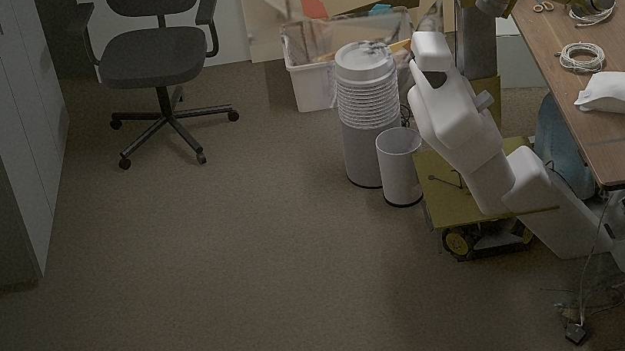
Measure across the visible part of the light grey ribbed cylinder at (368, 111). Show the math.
Physical span ≈ 66.7 cm
Edges: (362, 40), (375, 188)
Span in pixels = √((375 - 362)² + (188 - 40)²) = 149 px
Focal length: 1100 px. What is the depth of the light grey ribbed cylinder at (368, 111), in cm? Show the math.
Distance = focal length · physical span / span in pixels = 1100 · 66.7 / 149 = 492.4 cm
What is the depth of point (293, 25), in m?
5.648
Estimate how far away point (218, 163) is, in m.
5.157
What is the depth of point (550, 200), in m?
4.235
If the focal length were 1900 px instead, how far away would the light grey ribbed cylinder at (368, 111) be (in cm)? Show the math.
Distance = focal length · physical span / span in pixels = 1900 · 66.7 / 149 = 850.5 cm
